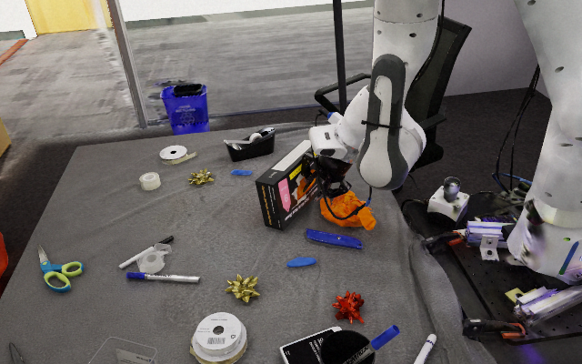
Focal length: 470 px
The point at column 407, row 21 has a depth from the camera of thirty-one inches.
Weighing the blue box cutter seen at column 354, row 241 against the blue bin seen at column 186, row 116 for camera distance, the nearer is the blue box cutter.
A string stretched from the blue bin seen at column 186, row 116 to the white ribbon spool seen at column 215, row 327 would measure eighty-two inches.
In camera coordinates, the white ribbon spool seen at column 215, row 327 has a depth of thirty-four inches.
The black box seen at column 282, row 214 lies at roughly forty-three inches from the camera.
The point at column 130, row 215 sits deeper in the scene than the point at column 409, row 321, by thirteen inches.
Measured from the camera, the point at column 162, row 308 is thirty-seven inches away.
